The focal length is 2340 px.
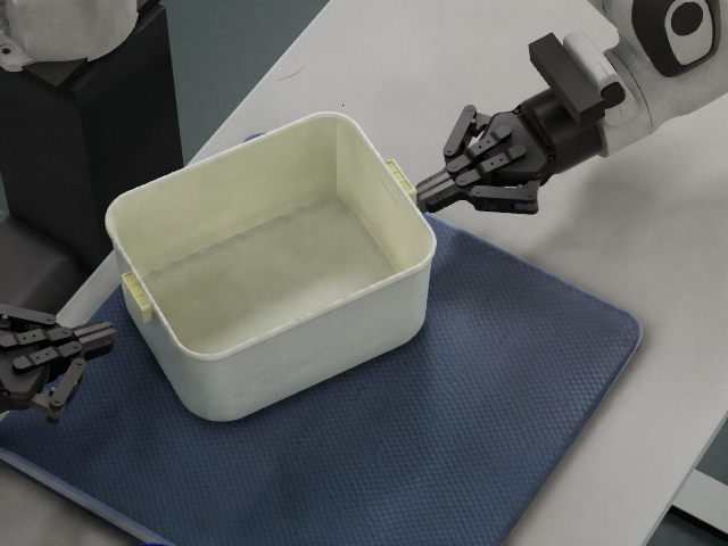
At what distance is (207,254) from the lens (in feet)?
7.07

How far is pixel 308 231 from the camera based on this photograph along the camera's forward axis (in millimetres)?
2169

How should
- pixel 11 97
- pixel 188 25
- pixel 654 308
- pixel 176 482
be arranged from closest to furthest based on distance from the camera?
pixel 176 482 → pixel 654 308 → pixel 11 97 → pixel 188 25

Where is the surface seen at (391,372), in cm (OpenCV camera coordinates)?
(2.5, 8.9, 207.8)

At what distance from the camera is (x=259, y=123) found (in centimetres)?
227.7

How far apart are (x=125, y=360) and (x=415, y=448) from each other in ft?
0.90

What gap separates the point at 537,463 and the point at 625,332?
0.528 ft

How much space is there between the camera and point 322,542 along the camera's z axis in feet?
6.49

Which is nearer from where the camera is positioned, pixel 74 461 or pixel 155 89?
pixel 74 461

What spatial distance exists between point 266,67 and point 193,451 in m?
1.37

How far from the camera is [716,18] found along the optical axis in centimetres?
207.3

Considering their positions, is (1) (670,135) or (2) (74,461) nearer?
(2) (74,461)

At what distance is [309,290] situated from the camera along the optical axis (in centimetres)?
212.9

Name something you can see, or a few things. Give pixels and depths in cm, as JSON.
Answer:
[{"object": "white box", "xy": [238, 255], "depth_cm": 215.3}]

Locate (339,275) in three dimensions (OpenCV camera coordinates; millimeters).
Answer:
(-22, 3, 2138)

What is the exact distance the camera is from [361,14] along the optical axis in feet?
7.75

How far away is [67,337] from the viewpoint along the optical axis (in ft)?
6.58

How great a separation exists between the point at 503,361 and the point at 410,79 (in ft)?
1.18
